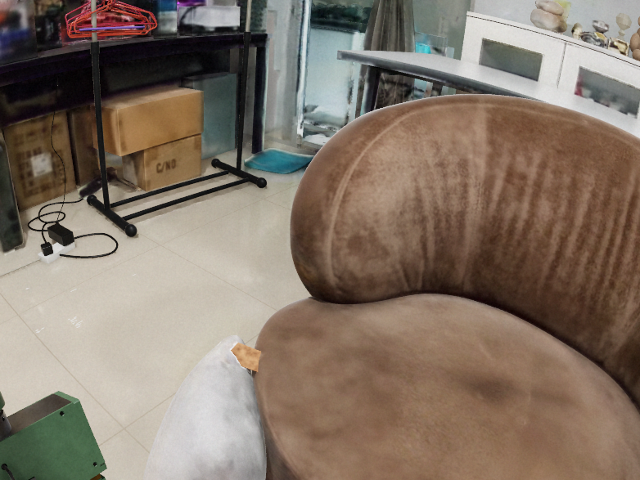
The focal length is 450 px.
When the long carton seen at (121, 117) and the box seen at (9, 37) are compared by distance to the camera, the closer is the box.
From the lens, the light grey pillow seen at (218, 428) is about 52.9 cm away.
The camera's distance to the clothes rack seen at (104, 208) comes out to 173.9 cm.
